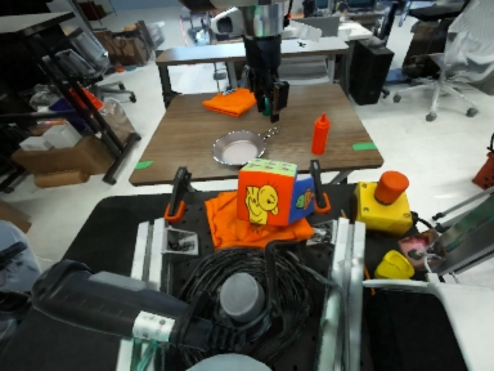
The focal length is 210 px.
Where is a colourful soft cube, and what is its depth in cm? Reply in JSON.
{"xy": [275, 200], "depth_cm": 28.4}
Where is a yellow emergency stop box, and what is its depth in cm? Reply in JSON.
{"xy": [372, 206], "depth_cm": 31.8}
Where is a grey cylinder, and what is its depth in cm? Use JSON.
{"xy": [242, 304], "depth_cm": 20.6}
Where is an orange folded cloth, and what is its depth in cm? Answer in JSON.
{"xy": [236, 108], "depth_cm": 65.8}
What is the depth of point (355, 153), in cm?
52.8
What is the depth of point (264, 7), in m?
0.331
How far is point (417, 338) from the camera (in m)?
0.195
